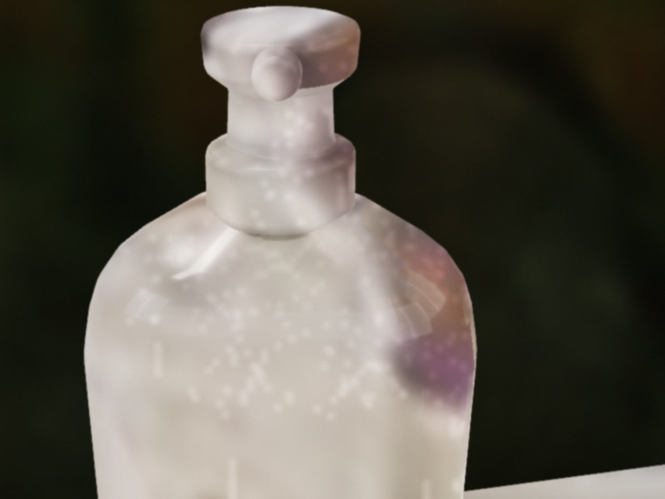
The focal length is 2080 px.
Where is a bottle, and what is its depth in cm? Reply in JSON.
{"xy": [345, 304], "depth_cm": 46.9}
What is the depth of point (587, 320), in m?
0.636
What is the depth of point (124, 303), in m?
0.479
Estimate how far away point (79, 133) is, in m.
0.570
